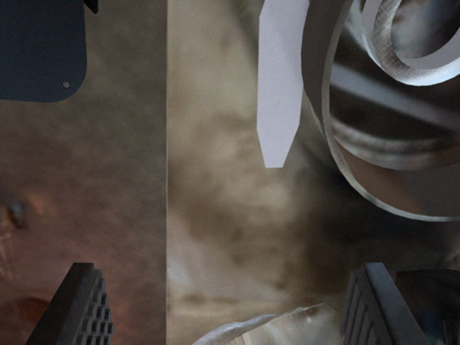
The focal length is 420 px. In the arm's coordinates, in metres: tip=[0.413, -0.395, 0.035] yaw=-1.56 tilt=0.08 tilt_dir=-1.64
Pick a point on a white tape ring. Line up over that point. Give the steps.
White tape ring: at (382, 9)
Spot straight below the gripper: (211, 133)
Gap right in the picture ~ 0.055 m
Gap up in the picture ~ 0.057 m
Picture right, in the arm's axes = (cos(yaw), sin(yaw)) = (cos(-1.56), sin(-1.56)) = (0.011, -1.000)
Picture up, in the arm's axes = (-sin(yaw), cos(yaw)) = (1.000, 0.011)
Move = gap right * picture right + gap up * picture up = 0.055 * (0.011, -1.000) + 0.057 * (1.000, 0.011) = (0.058, -0.054) m
New position = tip + move = (0.413, -0.395) + (0.058, -0.054) = (0.471, -0.449) m
Length of the move = sqrt(0.058**2 + (-0.054)**2) = 0.079 m
Lined up already (within 0.02 m)? 0.079 >= 0.02, so no
